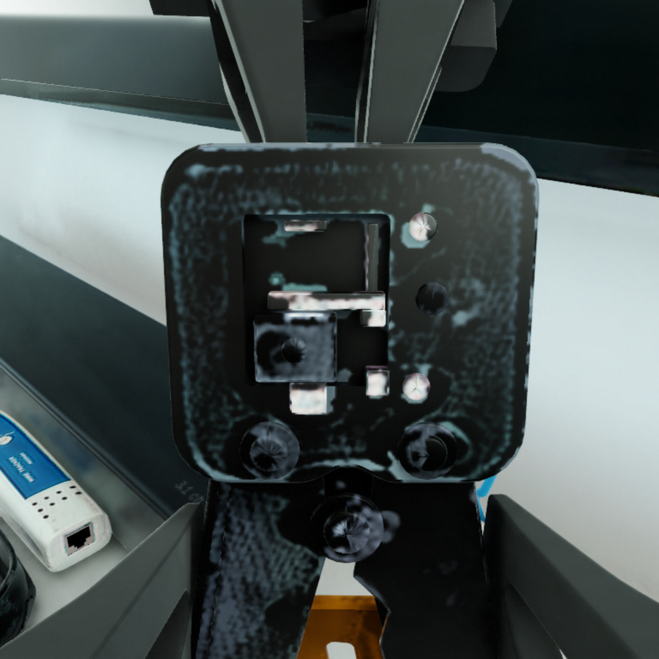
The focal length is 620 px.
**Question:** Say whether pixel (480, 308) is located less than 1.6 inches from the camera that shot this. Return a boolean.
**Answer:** False

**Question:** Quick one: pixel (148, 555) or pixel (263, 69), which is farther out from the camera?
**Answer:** Pixel (263, 69)

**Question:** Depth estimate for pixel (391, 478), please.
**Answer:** 3.6 inches

